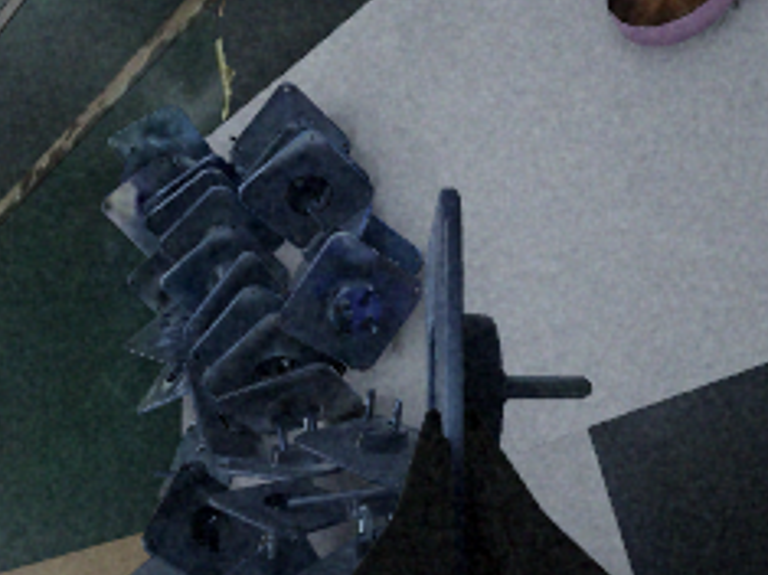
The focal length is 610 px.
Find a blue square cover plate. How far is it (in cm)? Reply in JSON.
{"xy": [361, 312], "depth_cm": 33.3}
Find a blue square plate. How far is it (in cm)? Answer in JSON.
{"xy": [455, 357], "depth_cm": 8.8}
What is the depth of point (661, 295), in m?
0.273
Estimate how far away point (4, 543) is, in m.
0.564
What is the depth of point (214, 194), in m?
0.395
